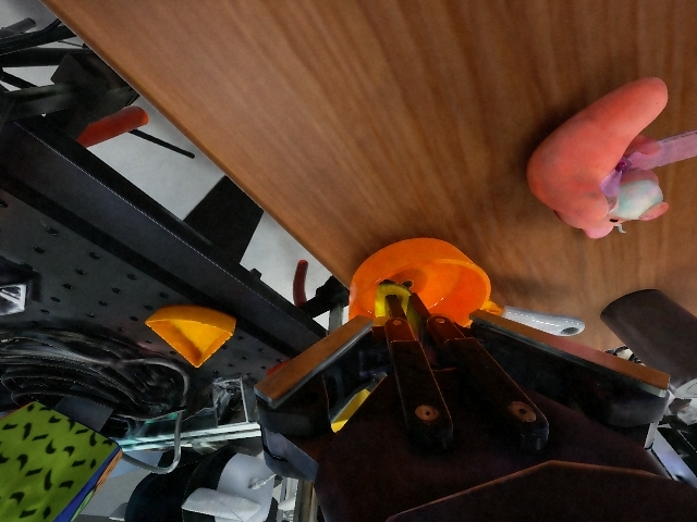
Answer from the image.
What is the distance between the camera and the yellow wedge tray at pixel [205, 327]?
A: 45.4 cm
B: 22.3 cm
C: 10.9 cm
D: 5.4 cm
B: 22.3 cm
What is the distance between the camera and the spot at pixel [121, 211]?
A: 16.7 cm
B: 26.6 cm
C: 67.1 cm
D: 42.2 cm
A: 16.7 cm
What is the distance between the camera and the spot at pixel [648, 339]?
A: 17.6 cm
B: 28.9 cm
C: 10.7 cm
A: 17.6 cm
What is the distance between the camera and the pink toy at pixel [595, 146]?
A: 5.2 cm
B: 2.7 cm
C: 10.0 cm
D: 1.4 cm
C: 10.0 cm
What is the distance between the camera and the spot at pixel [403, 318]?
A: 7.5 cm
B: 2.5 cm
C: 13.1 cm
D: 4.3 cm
C: 13.1 cm
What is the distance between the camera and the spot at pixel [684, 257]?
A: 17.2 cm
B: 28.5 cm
A: 17.2 cm
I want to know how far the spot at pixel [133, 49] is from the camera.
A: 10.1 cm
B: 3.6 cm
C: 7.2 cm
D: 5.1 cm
A: 10.1 cm
